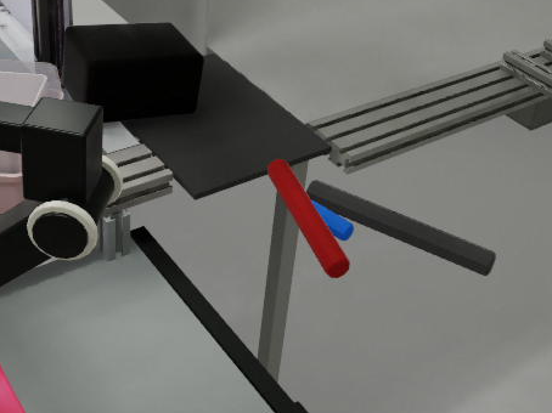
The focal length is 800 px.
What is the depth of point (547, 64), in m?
1.34
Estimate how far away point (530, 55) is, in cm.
134.7
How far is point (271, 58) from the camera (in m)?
1.23
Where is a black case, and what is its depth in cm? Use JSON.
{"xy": [103, 62], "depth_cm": 96.1}
